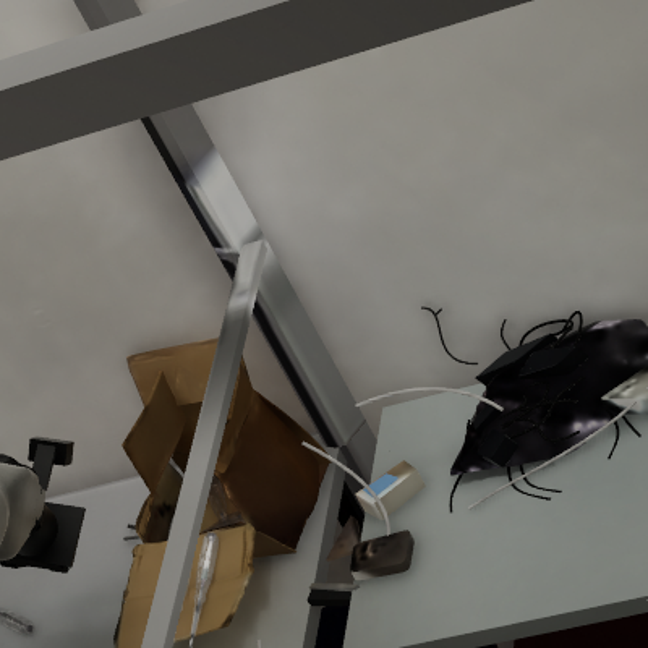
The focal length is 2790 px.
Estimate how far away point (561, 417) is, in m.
2.958
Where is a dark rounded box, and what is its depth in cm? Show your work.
Location: (386, 559)
Endpoints: (350, 565), (412, 548)
Size in the image = √((412 − 350)² + (565 − 548)²) = 64 px
Physical size ≈ 6.9 cm
Distance from the camera = focal length × physical size / size in the image = 2790 × 6.9 / 64 = 300.8 cm
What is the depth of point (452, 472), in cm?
297.9
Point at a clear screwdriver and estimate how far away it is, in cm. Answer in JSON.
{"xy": [10, 618], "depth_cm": 315.9}
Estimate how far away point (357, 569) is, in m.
2.931
